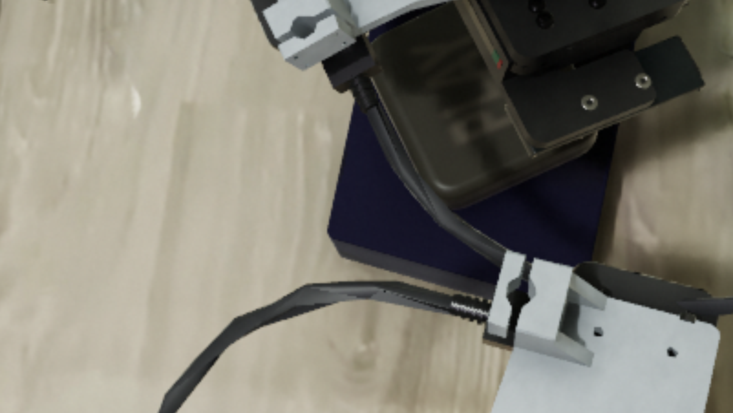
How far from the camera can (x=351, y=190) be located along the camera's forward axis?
0.544 metres

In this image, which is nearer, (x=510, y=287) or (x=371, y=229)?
(x=510, y=287)

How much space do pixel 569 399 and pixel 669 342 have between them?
3.1 centimetres

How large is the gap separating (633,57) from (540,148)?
4.5 centimetres

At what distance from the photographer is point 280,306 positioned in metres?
0.338

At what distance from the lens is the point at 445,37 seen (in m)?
0.528

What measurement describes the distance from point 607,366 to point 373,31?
0.286 m

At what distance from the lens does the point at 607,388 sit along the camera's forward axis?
12.30 inches

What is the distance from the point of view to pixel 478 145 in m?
0.514

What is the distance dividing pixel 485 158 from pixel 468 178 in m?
0.012

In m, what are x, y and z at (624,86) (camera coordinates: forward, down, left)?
(0.389, -0.040, -0.086)

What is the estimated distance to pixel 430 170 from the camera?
0.513m

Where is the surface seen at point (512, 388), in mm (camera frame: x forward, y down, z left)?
(315, 49, -39)

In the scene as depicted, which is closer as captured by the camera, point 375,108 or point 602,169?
point 375,108

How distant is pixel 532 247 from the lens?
0.529 meters

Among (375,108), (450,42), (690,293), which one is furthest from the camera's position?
(450,42)

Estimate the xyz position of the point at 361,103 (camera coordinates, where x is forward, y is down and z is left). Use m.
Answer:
(0.376, -0.033, 0.002)

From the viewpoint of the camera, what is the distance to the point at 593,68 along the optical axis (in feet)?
1.281

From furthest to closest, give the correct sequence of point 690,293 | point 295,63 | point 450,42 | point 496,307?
point 450,42 → point 295,63 → point 690,293 → point 496,307

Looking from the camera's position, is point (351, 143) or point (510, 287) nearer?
point (510, 287)

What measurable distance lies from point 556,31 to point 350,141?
0.193 metres

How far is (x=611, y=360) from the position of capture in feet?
1.032
